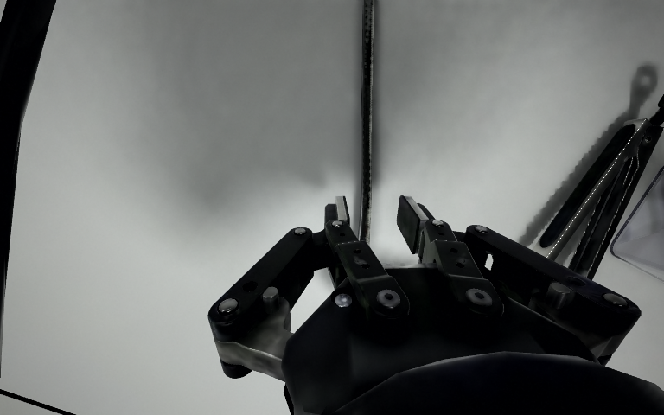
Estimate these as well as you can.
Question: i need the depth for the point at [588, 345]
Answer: approximately 73 millimetres

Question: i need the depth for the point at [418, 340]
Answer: approximately 68 millimetres

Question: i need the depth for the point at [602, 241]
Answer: approximately 210 millimetres

